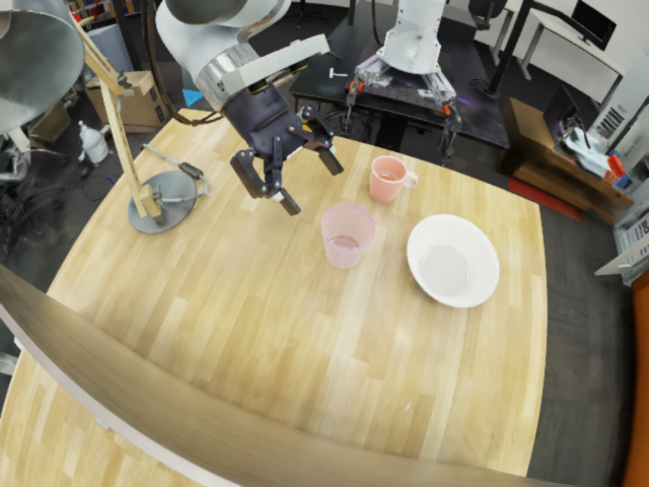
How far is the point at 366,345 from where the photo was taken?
1.312 ft

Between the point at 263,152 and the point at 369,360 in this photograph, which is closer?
the point at 263,152

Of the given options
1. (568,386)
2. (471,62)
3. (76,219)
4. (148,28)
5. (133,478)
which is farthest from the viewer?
(76,219)

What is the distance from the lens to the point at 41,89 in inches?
6.10

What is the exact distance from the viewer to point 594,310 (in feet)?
3.819

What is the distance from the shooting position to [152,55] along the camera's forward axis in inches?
8.51

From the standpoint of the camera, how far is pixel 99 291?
0.412 metres

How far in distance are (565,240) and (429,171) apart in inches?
58.52

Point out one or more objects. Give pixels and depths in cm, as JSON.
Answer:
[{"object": "white jug", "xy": [98, 151], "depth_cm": 148.1}, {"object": "desk lamp", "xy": [47, 76], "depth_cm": 15.2}, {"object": "white bowl", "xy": [433, 261], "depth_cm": 46.2}, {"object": "pink mug", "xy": [380, 191], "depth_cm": 49.3}]

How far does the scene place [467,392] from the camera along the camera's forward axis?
0.365 m

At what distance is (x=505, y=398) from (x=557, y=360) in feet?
3.699

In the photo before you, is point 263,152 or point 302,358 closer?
point 263,152

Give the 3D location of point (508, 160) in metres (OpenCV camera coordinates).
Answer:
(1.103, -0.495, 1.505)

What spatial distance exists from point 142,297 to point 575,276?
1929 mm

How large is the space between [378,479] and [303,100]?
2.037m

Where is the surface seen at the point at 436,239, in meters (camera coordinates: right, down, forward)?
(0.189, -0.006, 0.477)

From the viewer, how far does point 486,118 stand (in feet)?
2.300

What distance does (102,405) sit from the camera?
0.317ft
